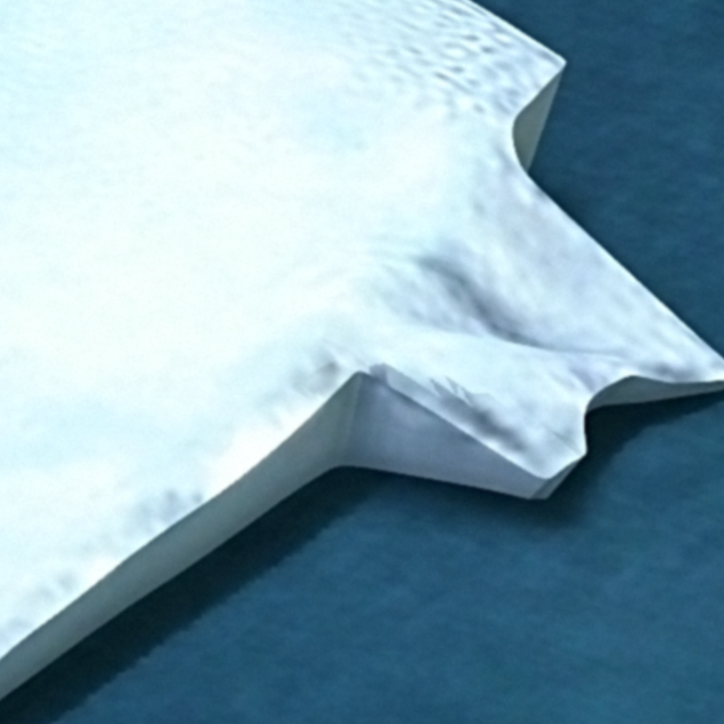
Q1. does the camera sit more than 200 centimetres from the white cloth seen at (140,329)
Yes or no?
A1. no

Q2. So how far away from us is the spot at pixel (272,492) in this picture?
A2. ~101.0 centimetres

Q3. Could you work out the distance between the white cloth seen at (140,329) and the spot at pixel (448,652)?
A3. ~8.3 centimetres

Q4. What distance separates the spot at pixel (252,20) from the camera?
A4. ~107.1 centimetres

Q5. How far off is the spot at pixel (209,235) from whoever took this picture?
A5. ~102.7 centimetres

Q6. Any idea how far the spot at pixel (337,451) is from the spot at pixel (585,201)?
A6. ~11.4 centimetres

